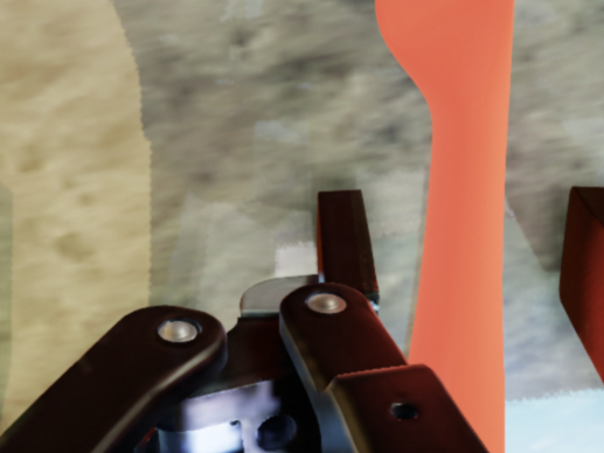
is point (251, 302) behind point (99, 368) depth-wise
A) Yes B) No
A
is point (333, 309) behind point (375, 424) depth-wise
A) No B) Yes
B
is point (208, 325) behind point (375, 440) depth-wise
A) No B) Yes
B
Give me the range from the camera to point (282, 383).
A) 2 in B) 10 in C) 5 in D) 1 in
C
